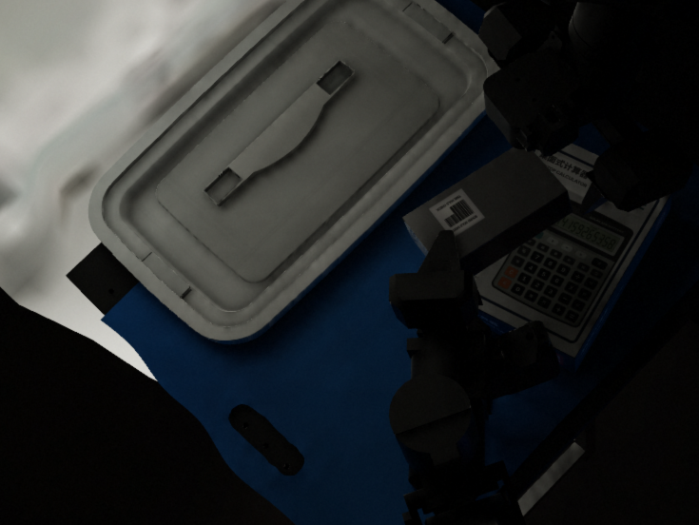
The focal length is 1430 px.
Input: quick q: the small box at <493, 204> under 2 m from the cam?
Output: Yes.
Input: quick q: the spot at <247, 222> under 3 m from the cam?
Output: Yes.
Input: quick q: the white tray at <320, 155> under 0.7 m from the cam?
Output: No.
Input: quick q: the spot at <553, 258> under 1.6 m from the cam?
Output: Yes.
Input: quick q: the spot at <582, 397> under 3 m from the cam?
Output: Yes.
